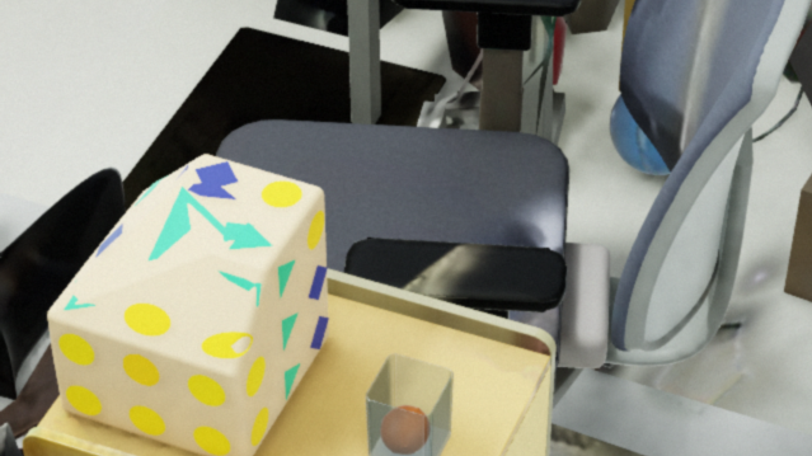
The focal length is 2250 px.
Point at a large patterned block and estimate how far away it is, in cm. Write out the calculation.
Position in the image: (221, 236)
Endpoints: (151, 439), (239, 164)
Apparent size = sqrt((239 - 151)^2 + (439 - 164)^2) = 289 px
Actual size: about 24.6 cm
Depth = focal length * actual size / apparent size = 2250 * 24.6 / 289 = 191.5 cm
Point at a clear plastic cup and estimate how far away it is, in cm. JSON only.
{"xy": [397, 450], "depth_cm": 190.0}
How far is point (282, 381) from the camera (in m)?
1.936
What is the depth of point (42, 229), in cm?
339.1
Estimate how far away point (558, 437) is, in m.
3.098
